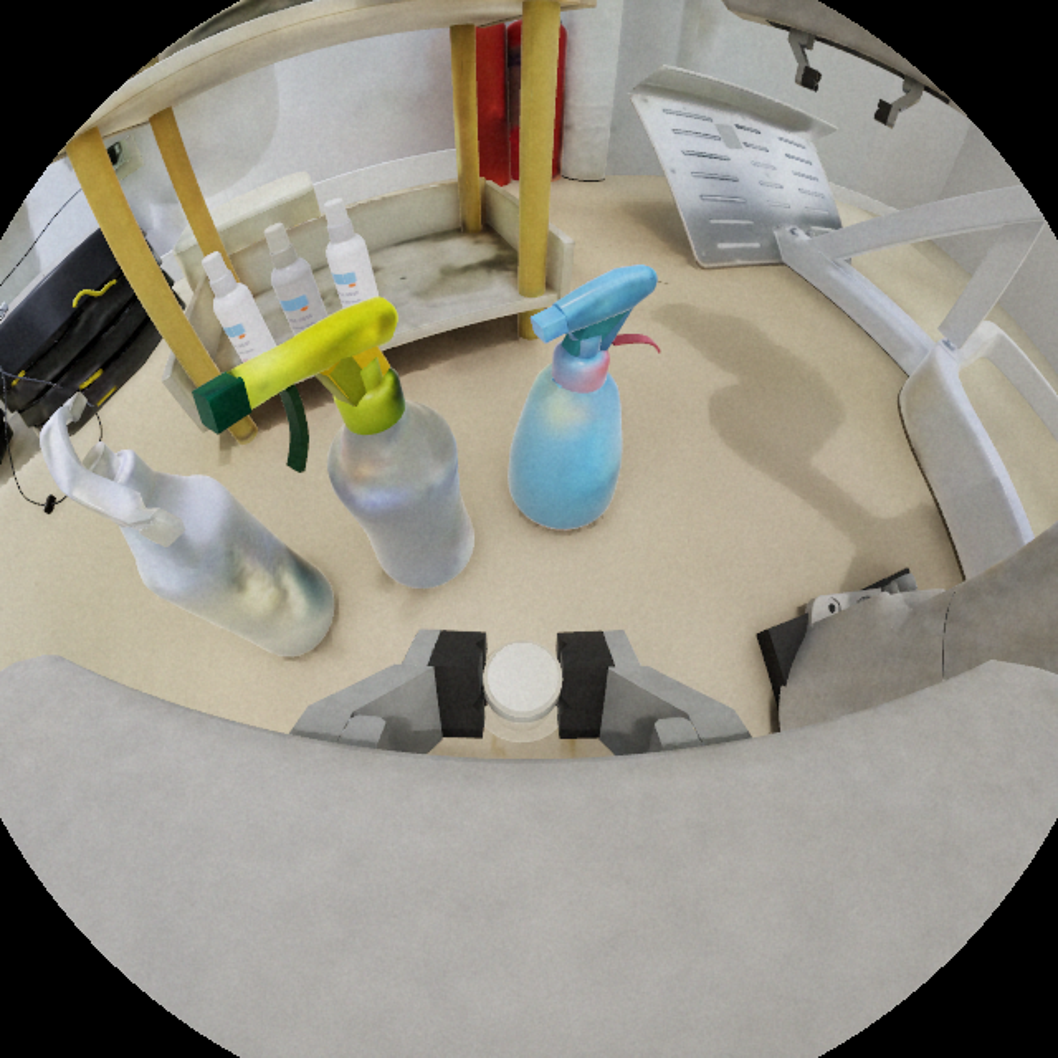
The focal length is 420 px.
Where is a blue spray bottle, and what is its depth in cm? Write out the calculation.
Location: (548, 490)
Endpoints: (512, 439), (621, 457)
Apparent size = sqrt((621 - 512)**2 + (457 - 439)**2) = 110 px
Real size ~ 7.4 cm
Distance = focal length * real size / apparent size = 420 * 7.4 / 110 = 28.3 cm
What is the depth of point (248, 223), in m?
0.43
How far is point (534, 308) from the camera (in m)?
0.39
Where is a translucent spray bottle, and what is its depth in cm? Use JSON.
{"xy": [209, 557], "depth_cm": 15.7}
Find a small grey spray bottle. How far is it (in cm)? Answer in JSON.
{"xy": [293, 286], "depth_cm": 26.9}
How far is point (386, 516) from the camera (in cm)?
20.3
